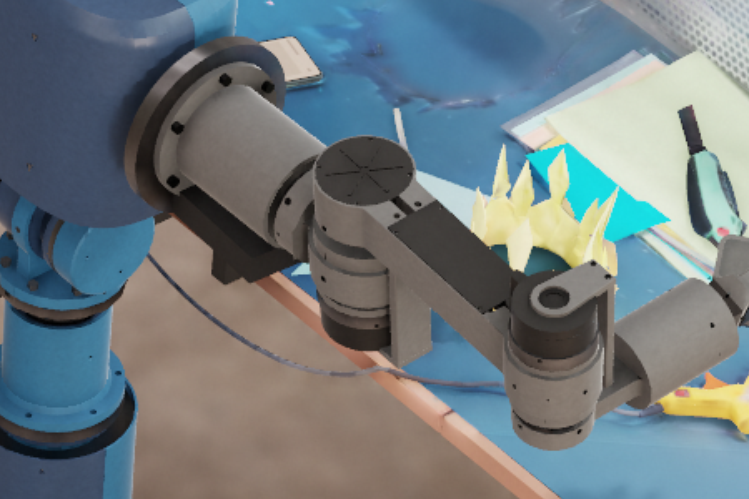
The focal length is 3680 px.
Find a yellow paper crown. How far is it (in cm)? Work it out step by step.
Location: (538, 227)
Opposite edges: (472, 205), (610, 213)
Size in the image = √((610 - 472)² + (213 - 205)²) = 138 px
Actual size ≈ 13.1 cm
Depth = focal length × actual size / size in the image = 3680 × 13.1 / 138 = 349.3 cm
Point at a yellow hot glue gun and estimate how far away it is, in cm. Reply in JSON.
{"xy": [713, 401], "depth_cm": 344.0}
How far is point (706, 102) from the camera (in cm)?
381.9
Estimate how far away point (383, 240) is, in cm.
292.7
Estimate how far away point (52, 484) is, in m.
3.467
